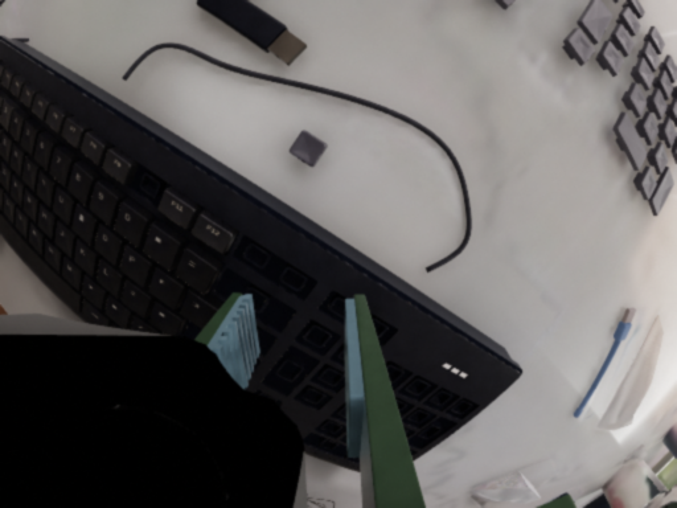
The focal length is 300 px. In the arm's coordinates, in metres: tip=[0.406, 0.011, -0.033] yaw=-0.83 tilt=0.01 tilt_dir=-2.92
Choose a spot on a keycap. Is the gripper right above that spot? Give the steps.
Keycap: pixel (303, 144)
Spot straight below the gripper: (307, 287)
Error right in the image ~ 0.000 m
Error up in the image ~ 0.061 m
Image right, in the arm's axes = (cos(yaw), sin(yaw)) = (cos(-0.83), sin(-0.83)) = (0.675, -0.738)
Image up, in the arm's axes = (-sin(yaw), cos(yaw)) = (0.738, 0.675)
Move = error right * image right + error up * image up = 0.000 * (0.675, -0.738) + 0.061 * (0.738, 0.675) = (0.045, 0.041) m
Target = tip + move = (0.406, 0.011) + (0.045, 0.041) = (0.451, 0.052) m
Distance to move = sqrt(0.045**2 + 0.041**2) = 0.061 m
Lined up (within 0.02 m)? 0.061 >= 0.02, so no
